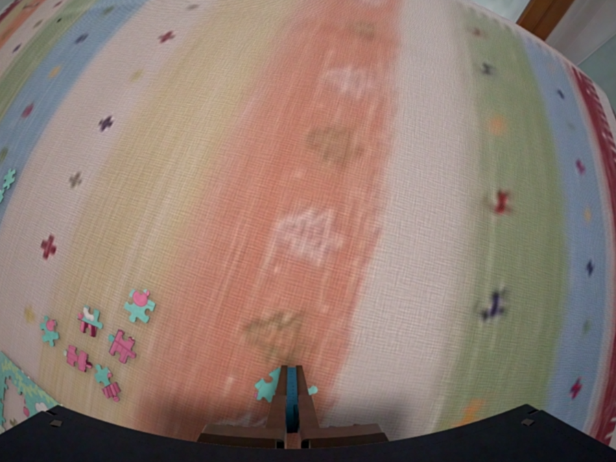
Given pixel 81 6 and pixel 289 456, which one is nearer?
pixel 289 456

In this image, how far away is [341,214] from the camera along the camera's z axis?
194mm

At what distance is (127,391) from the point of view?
0.152 m

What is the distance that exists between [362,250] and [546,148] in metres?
0.239

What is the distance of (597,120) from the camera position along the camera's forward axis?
261mm

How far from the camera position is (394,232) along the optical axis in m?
0.193

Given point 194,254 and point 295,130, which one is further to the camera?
point 295,130

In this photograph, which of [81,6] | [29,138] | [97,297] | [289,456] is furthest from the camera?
[81,6]

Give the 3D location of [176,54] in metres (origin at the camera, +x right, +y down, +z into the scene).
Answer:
(-0.124, -0.170, 0.227)

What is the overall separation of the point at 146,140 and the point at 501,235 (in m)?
0.290

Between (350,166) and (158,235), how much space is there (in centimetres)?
14.2

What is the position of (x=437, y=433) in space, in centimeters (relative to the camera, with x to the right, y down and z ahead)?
(3.8, 5.8, 6.6)

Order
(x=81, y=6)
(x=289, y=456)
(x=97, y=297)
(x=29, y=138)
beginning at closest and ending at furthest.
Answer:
(x=289, y=456), (x=97, y=297), (x=29, y=138), (x=81, y=6)

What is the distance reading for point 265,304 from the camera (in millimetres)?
175

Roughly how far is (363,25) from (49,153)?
0.340 m

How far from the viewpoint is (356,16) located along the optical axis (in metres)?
0.255

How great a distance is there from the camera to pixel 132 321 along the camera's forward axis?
0.163 m

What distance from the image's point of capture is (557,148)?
231 mm

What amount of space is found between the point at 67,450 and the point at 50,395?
184mm

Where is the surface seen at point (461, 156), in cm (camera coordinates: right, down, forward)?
(12.6, -6.0, 21.4)

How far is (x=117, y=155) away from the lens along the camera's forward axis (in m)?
0.196

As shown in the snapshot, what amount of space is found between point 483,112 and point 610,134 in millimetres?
295

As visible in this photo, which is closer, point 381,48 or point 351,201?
point 351,201
